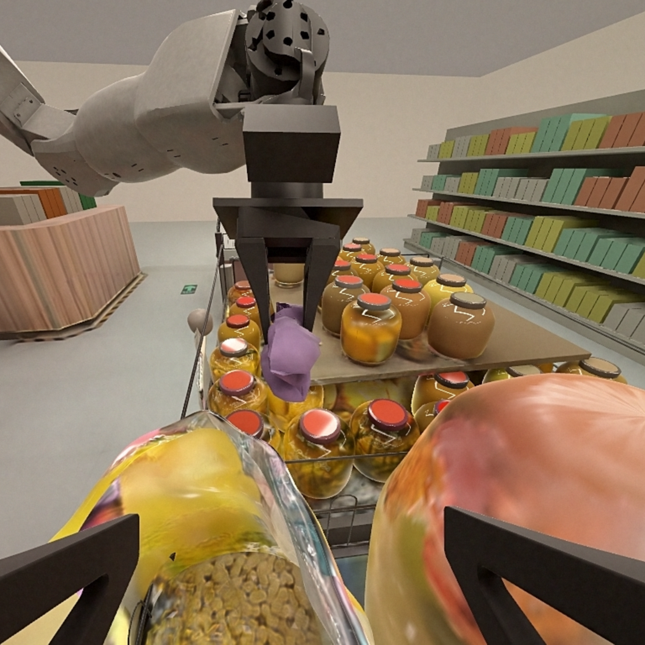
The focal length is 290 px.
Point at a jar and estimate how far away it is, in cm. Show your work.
Position in the image: (468, 334)
Endpoints: (450, 357), (471, 293)
Apparent size = √((471 - 450)² + (357 - 293)²) = 67 px
Actual size ≈ 14.9 cm
Distance = focal length · actual size / apparent size = 290 · 14.9 / 67 = 64.5 cm
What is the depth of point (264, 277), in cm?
19.6
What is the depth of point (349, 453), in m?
0.488
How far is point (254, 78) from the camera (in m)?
0.223
